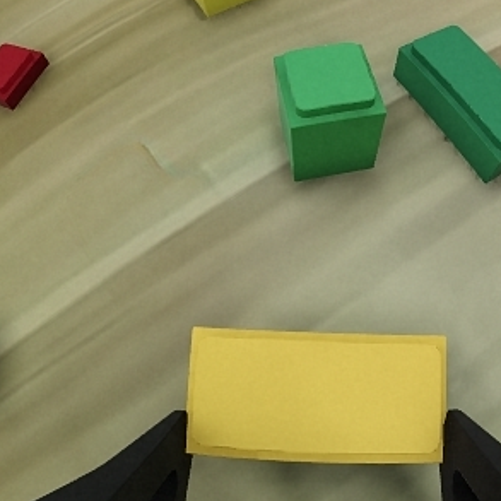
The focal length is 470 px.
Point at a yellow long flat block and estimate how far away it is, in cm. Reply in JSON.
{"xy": [392, 399], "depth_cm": 10.6}
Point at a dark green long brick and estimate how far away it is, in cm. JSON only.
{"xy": [452, 67], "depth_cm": 16.7}
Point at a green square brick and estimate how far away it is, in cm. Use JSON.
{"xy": [332, 130], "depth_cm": 15.0}
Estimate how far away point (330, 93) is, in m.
0.142
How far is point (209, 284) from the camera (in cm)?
17.0
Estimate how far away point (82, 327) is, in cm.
16.7
